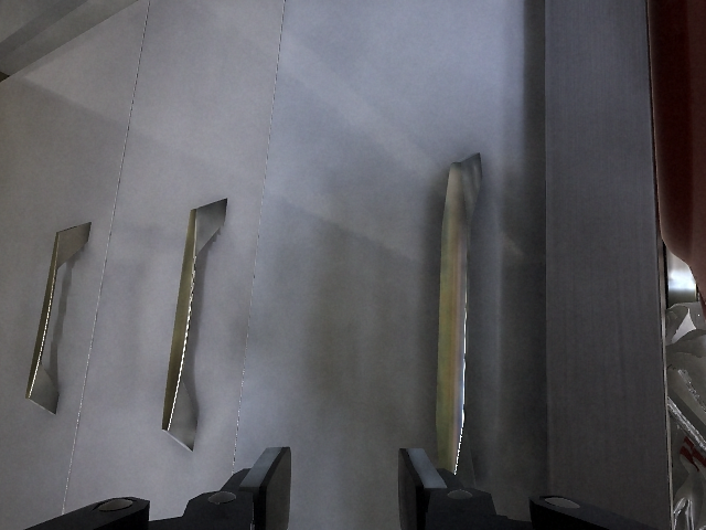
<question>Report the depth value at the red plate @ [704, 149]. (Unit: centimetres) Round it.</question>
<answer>Approximately 18 cm.</answer>
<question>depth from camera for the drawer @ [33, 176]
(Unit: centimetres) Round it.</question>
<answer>It's roughly 56 cm from the lens.</answer>
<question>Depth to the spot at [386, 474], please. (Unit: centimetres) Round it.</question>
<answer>About 25 cm from the camera.</answer>
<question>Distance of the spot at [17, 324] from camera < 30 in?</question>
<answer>Yes</answer>
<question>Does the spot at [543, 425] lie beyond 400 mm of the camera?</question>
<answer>No</answer>
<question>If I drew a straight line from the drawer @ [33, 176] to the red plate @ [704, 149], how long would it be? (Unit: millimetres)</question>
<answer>Estimated: 641 mm.</answer>
